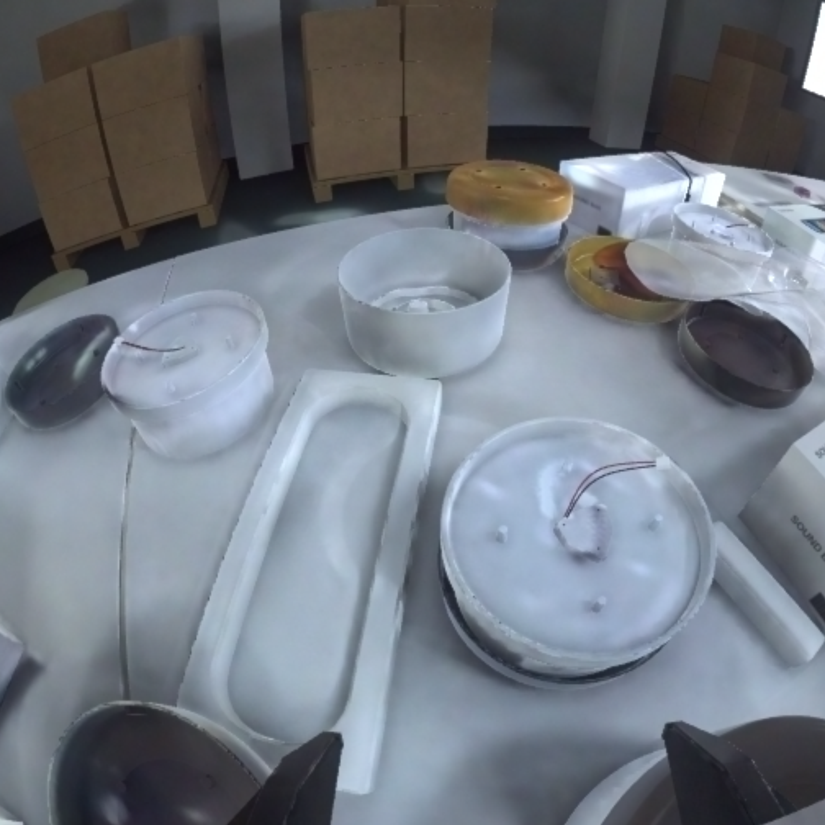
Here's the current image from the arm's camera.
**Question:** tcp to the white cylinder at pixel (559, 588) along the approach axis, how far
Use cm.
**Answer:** 15.1 cm

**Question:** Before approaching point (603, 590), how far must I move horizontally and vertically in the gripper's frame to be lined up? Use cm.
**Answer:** Right by 6.3 cm, down by 4.3 cm

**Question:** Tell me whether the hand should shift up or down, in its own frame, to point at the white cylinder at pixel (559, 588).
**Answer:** Down

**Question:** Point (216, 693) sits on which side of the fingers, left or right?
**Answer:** Left

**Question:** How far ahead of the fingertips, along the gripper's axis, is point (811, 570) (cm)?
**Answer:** 19.2 cm

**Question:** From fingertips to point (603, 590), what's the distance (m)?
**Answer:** 0.169 m

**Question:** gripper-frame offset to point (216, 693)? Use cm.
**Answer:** Left by 17.1 cm, down by 11.1 cm, forward by 11.5 cm

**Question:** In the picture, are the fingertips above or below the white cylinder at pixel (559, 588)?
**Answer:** Below

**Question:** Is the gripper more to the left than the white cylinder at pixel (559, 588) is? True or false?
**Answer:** True

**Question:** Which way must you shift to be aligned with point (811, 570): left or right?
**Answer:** Right

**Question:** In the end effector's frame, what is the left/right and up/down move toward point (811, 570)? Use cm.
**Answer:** Right by 25.3 cm, down by 7.3 cm

